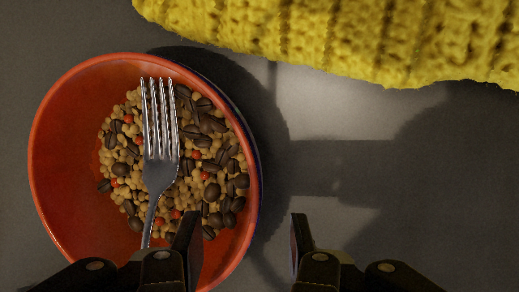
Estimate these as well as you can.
The silver utensil at column 156, row 173: nearer than 7.6 cm to the end effector's fingertips? Nope.
How far across, left or right, is the surface at column 73, row 251 from the jaws? 10.7 cm to the left.
Within 3.8 cm, is the end effector aimed at the surface at column 275, row 178? Yep.
